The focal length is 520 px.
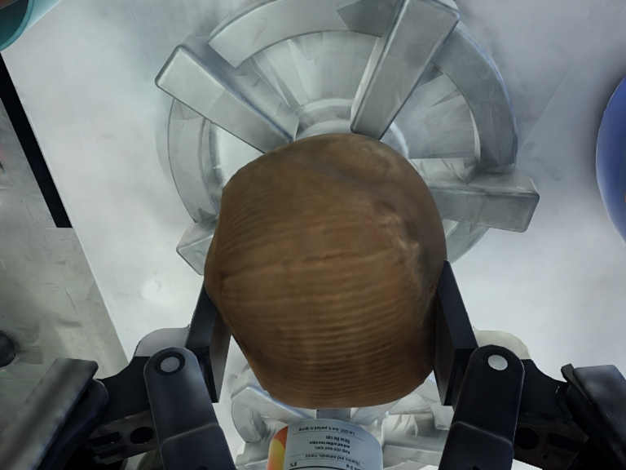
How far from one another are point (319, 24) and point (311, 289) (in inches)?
3.57

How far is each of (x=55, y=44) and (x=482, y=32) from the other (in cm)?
15.0

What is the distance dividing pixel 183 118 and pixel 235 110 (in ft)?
0.09

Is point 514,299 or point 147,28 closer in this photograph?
point 147,28

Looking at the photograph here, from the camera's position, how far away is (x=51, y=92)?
0.659ft

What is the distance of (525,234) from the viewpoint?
222mm

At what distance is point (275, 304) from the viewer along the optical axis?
12.1cm

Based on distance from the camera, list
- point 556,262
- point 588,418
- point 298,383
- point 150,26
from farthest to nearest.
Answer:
point 556,262 → point 150,26 → point 298,383 → point 588,418

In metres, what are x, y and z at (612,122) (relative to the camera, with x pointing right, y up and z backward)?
(0.100, 0.037, -0.173)

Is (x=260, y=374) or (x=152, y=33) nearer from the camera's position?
(x=260, y=374)

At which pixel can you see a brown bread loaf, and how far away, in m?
[351,324], 0.122 m

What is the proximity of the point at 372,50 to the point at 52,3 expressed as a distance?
0.318 feet

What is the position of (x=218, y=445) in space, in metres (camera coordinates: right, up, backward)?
(-0.017, -0.039, -0.096)

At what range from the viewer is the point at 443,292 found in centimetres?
14.0

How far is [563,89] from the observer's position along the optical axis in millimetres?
183

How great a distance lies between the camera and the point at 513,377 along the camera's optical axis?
0.368 ft

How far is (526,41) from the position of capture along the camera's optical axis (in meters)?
0.17

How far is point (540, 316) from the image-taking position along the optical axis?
0.823 feet
